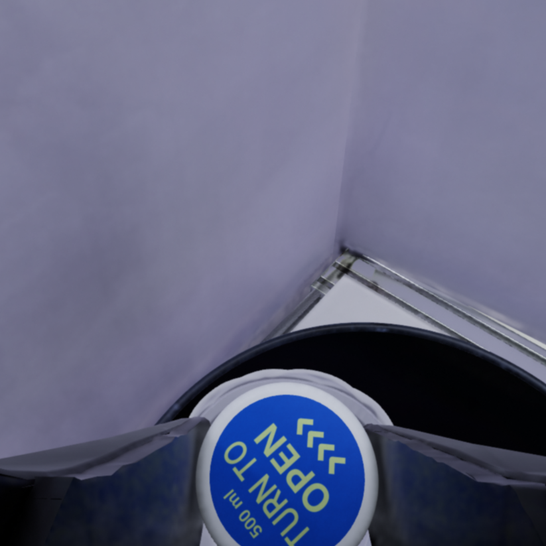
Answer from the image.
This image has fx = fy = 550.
How far is pixel [470, 397] away from pixel [305, 362] in centimetres?

8.7 cm

How far is pixel [328, 296] away from pixel [334, 478] in centimetres?

52.1 cm

How far is pixel [374, 298] away from pixel [395, 345] in centimetres?

33.0 cm

In this picture, how far from the camera is pixel [395, 345] in centimetres?

28.2 cm

